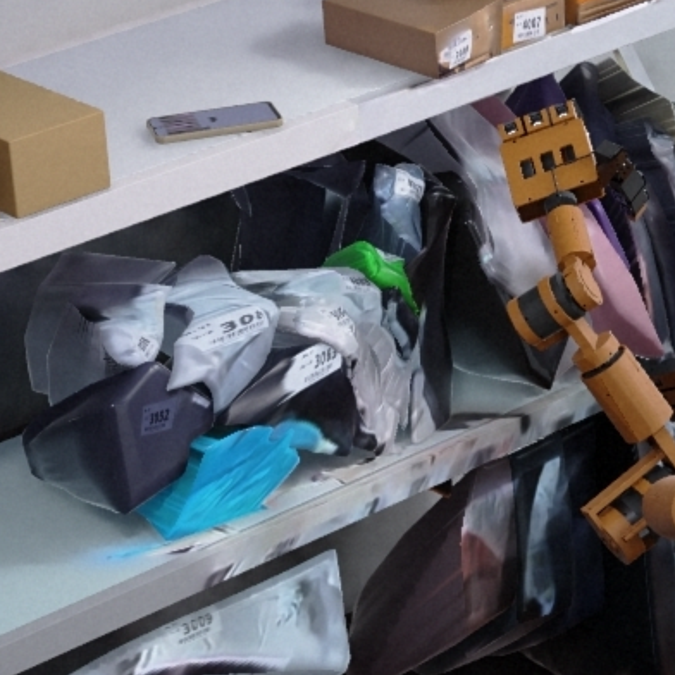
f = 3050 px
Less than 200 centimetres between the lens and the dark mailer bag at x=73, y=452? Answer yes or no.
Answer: no
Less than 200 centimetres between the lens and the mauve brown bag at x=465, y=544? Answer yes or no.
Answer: no
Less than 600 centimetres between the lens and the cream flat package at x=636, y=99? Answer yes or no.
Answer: yes
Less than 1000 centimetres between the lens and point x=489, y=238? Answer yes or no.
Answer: yes
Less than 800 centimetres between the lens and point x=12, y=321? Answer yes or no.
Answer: yes
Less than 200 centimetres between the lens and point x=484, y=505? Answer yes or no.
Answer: no
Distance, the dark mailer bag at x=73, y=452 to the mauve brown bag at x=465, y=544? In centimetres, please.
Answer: about 63 centimetres
